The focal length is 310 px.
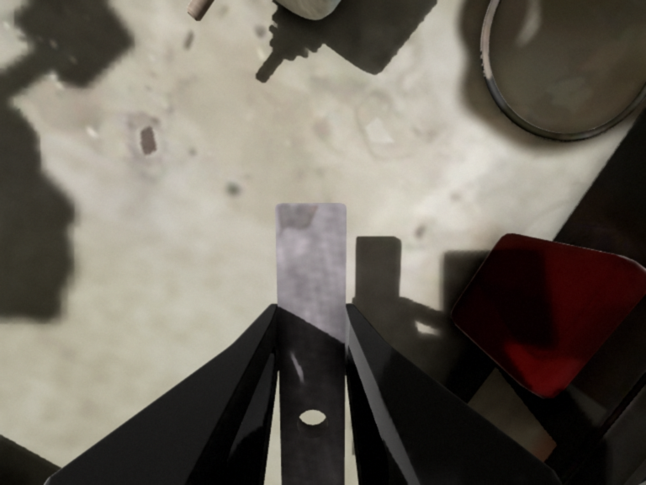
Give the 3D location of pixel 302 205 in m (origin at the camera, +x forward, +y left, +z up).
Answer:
(0.104, 0.007, 0.012)

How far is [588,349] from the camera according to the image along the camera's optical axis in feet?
0.380

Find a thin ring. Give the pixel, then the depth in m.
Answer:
(489, 75), 0.175 m

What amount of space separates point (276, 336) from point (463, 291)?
0.133 m

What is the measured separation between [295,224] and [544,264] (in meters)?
0.119

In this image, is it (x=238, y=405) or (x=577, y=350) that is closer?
(x=238, y=405)

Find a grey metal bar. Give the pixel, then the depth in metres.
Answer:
(313,343), 0.111 metres

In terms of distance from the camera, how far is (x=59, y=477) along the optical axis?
4.1cm

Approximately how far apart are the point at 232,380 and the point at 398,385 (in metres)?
0.033

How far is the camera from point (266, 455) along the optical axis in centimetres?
9.1

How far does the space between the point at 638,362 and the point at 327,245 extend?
116 millimetres

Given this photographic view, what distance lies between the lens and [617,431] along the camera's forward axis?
10.0 cm

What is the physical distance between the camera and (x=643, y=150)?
0.161 meters

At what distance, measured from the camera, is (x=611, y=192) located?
0.543 feet

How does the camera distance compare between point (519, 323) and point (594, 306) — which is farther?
point (519, 323)

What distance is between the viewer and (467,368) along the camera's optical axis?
0.190 metres

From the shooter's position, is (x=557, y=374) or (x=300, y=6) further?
(x=300, y=6)

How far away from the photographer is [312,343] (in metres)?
0.111

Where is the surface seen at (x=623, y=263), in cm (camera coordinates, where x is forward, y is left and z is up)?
(11.2, -10.8, -0.7)
